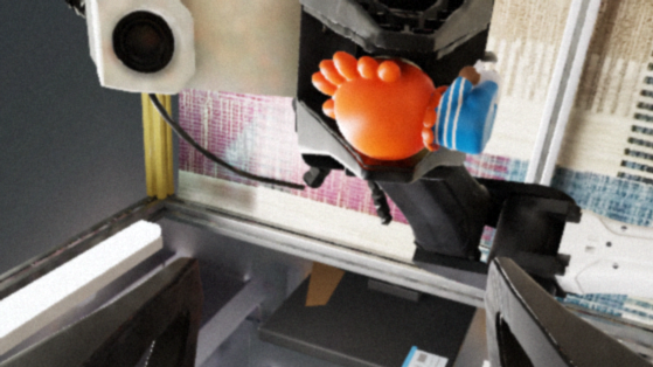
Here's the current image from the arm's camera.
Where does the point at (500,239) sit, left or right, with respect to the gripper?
That's right.

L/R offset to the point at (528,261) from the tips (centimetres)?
From here, 13.6 cm right.

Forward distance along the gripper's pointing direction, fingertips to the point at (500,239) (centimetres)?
Around 32.4 cm forward.

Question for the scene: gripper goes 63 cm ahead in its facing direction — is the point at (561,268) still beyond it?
no

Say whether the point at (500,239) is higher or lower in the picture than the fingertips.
The point at (500,239) is higher in the picture.

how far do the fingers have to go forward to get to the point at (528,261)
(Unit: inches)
Around 11.6 in to go.

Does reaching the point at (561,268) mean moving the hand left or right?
Hmm, right.

